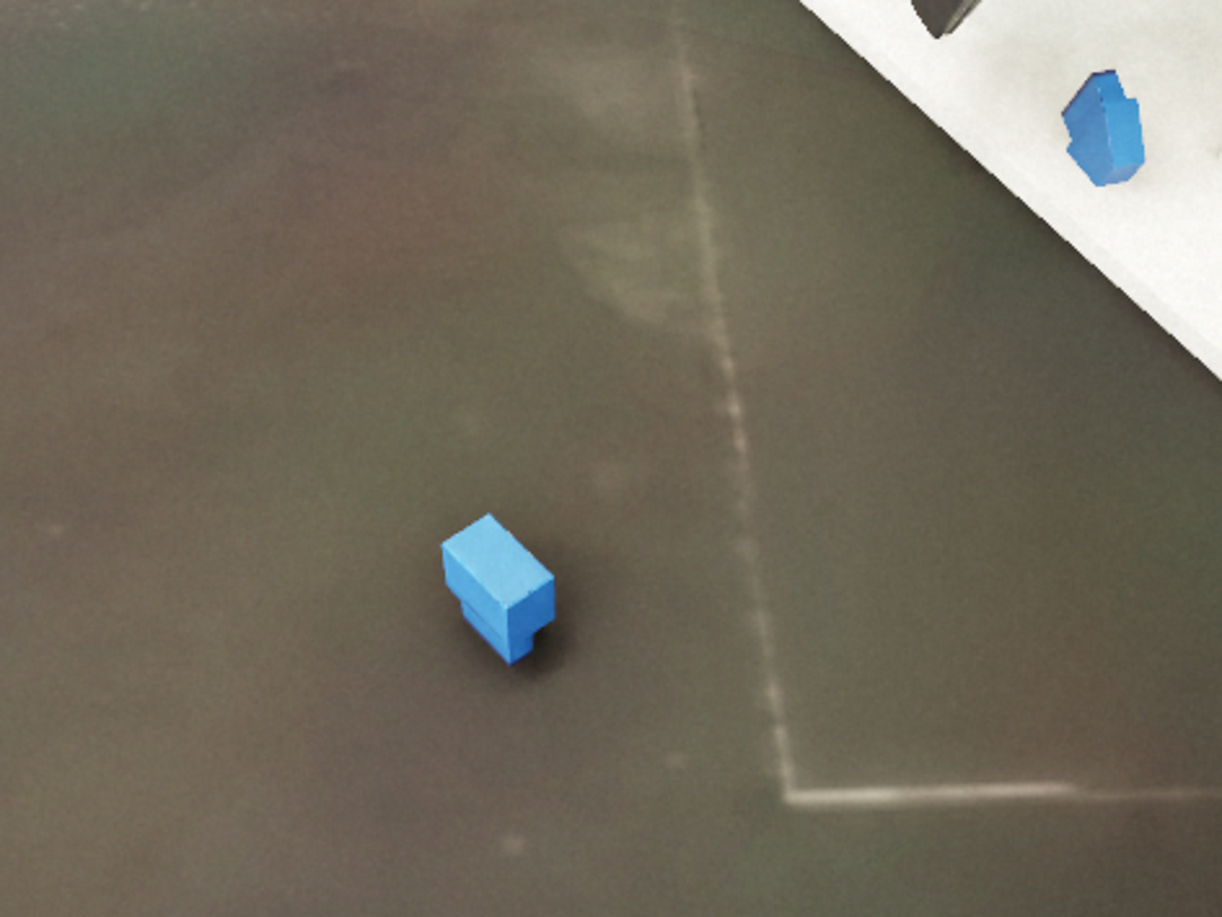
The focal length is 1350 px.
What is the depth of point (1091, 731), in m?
0.269
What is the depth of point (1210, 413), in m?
0.319
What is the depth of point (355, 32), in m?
0.432
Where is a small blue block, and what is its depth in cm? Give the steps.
Position in the image: (1104, 130)
Endpoints: (1094, 73), (1111, 183)
Span in the image = sqrt((1111 - 1094)^2 + (183 - 73)^2) = 111 px
Real span ≈ 2.9 cm
Depth = focal length * real span / span in the image = 1350 * 2.9 / 111 = 35.3 cm
